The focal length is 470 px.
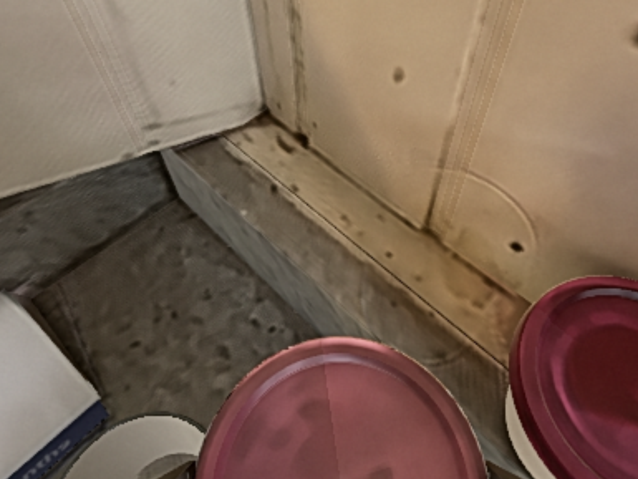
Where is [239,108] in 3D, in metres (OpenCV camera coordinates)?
(-0.050, -0.085, 0.295)

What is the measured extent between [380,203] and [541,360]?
130 millimetres

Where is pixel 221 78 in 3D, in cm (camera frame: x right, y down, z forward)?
(-5.7, -9.5, 26.8)

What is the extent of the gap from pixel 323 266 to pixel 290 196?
0.163 feet

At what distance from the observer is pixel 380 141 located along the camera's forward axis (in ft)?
0.790

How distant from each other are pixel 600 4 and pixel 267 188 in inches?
7.65

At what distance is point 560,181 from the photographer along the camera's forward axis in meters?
0.172

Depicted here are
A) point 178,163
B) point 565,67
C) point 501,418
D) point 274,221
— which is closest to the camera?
point 565,67

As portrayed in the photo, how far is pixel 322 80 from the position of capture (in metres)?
0.244

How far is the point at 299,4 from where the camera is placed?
21.7 centimetres

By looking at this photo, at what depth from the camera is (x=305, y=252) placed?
25.5 centimetres

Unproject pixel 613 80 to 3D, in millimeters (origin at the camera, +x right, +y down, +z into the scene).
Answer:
(88, -48, 132)

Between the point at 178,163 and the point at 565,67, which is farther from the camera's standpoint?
the point at 178,163

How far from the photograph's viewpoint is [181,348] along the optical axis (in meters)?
0.307

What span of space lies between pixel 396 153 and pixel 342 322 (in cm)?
9.3

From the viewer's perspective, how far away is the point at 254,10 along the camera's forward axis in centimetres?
24.8

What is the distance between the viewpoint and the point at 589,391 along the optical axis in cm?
15.6

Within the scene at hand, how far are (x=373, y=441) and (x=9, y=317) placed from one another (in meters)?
0.239

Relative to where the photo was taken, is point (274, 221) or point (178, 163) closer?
point (274, 221)

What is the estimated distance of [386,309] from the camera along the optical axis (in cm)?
23.7

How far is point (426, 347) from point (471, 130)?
102 millimetres

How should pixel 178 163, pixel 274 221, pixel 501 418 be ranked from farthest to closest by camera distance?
pixel 178 163 → pixel 274 221 → pixel 501 418
